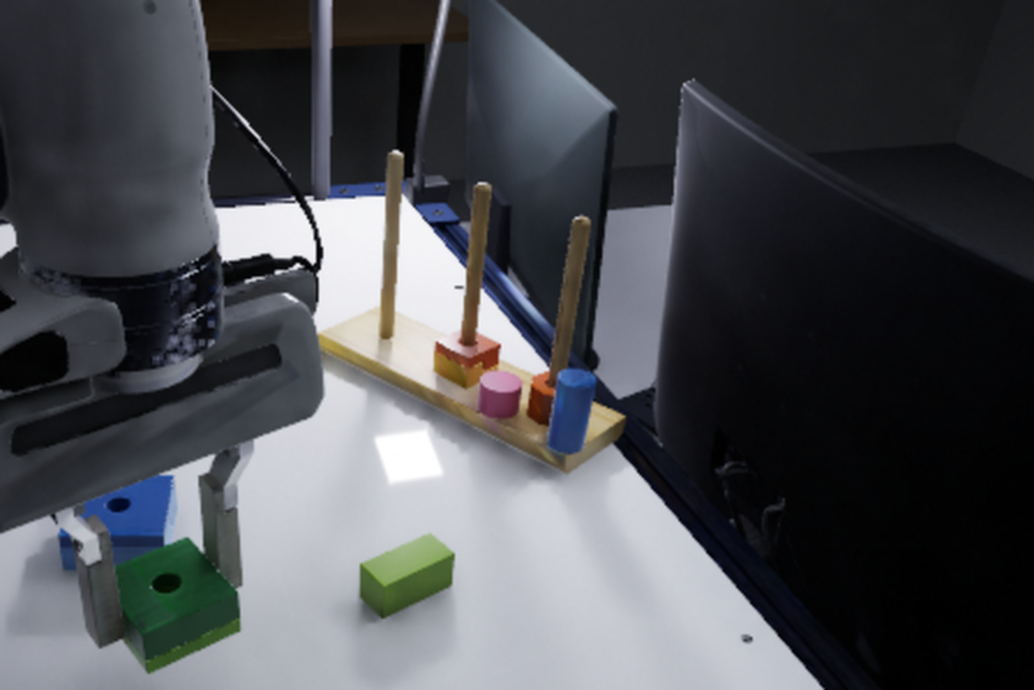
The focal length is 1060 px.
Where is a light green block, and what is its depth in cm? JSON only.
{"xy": [421, 571], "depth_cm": 69.2}
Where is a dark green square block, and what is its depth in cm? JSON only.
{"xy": [178, 610], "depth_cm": 58.0}
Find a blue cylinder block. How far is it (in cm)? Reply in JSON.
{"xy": [582, 381], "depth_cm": 79.7}
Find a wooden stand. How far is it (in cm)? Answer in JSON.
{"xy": [365, 349], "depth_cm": 94.4}
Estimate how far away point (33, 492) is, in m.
0.493
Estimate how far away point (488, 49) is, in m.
1.410
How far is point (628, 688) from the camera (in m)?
0.655
